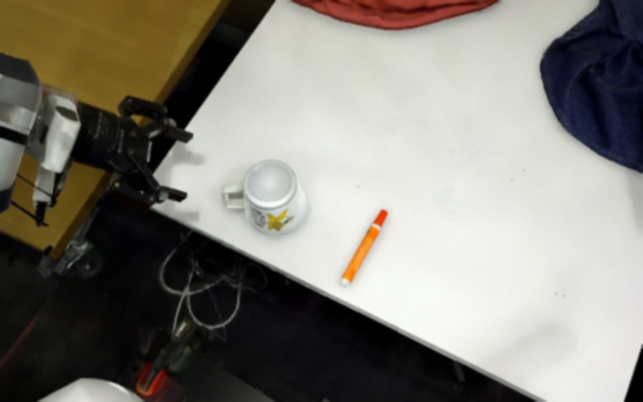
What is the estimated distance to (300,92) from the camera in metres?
1.078

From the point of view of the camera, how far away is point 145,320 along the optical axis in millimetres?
850

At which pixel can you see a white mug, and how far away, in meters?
(274,207), 0.894 meters

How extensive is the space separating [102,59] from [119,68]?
3.9 centimetres

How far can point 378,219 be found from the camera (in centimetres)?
95.7

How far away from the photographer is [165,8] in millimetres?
1169

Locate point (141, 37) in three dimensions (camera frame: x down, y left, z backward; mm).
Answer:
(-292, 321, -1142)

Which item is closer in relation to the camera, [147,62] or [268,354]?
[147,62]

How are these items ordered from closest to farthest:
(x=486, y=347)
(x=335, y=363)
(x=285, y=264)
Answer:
1. (x=486, y=347)
2. (x=285, y=264)
3. (x=335, y=363)

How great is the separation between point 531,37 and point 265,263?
0.600m

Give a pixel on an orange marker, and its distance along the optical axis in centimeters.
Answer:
(349, 273), 92.2 centimeters

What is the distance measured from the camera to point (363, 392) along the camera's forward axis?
1562 mm

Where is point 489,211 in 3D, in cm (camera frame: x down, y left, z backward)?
(1.6, -25.4, -97.0)

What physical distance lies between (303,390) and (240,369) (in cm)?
16.5

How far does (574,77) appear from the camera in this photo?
40.26 inches

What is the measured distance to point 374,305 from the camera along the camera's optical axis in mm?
916

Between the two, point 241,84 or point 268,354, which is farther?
point 268,354

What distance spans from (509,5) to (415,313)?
0.589m

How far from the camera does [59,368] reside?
82.8cm
